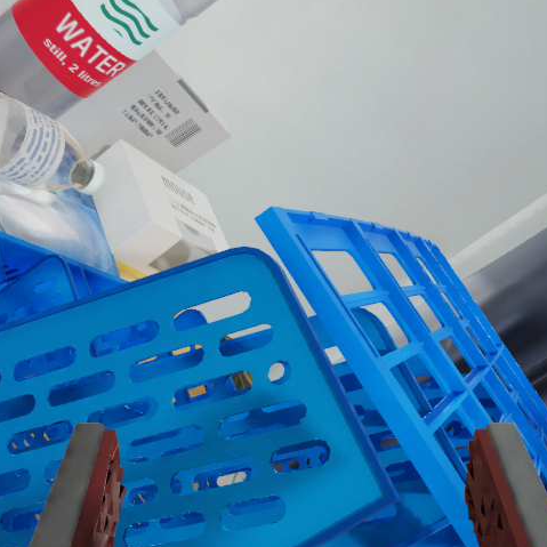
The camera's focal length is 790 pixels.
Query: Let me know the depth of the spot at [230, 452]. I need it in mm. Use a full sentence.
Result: The camera sees the spot at [230, 452] at a depth of 206 mm.
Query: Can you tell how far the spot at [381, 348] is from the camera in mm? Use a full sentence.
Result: The z-distance from the camera to the spot at [381, 348] is 277 mm.
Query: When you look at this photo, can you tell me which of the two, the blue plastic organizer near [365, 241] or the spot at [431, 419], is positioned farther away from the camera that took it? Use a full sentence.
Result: Of the blue plastic organizer near [365, 241] and the spot at [431, 419], the camera is farther from the blue plastic organizer near [365, 241].
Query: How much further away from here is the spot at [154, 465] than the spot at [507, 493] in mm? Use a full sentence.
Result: The difference in camera distance, the spot at [154, 465] minus the spot at [507, 493], is 86 mm.
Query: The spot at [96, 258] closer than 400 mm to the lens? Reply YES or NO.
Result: NO
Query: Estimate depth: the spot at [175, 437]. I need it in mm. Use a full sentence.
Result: In camera coordinates, the spot at [175, 437] has a depth of 306 mm.
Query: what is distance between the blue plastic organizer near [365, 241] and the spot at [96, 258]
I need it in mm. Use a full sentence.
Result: The straight-line distance between the blue plastic organizer near [365, 241] and the spot at [96, 258] is 395 mm.
